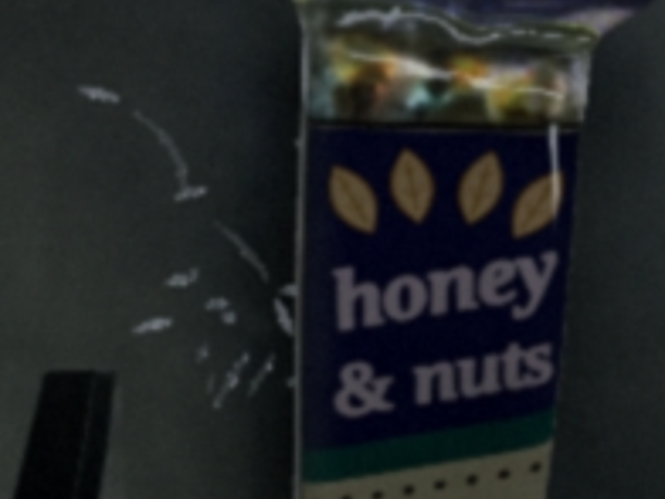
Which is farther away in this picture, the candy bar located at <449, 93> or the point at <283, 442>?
The point at <283, 442>.
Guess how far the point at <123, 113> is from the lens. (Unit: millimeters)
209 millimeters.
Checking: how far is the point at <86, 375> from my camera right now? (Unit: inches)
6.0 inches.
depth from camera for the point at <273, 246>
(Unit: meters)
0.218 meters.
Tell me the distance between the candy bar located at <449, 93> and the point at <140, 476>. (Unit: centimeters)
7.5 centimeters.
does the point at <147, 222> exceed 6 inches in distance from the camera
Yep.
